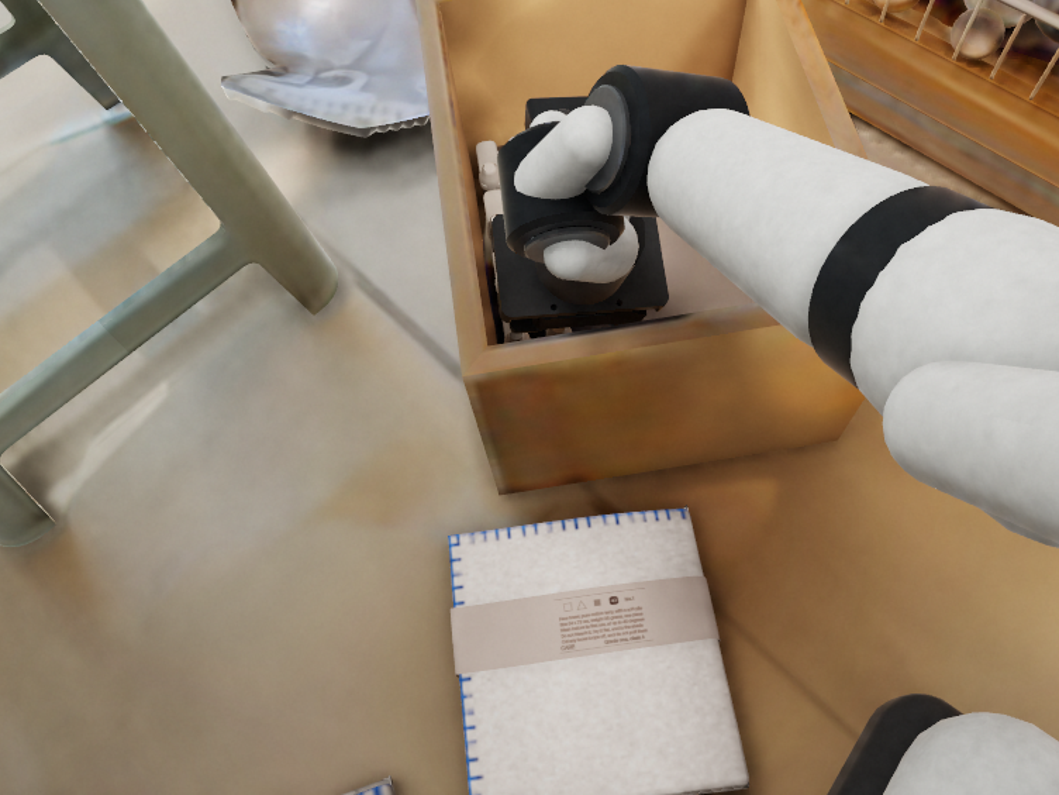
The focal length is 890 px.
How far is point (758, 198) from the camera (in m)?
0.29
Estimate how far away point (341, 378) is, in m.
0.70
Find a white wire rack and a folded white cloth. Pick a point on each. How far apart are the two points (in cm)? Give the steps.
White wire rack: at (1038, 10), depth: about 57.0 cm
Folded white cloth: at (624, 709), depth: about 54.7 cm
Difference in the image plane: about 51.6 cm
Depth difference = 57.0 - 54.7 = 2.3 cm
Distance = sqrt(difference in the image plane^2 + depth difference^2) = sqrt(51.6^2 + 2.3^2) = 51.7 cm
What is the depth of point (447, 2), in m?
0.61
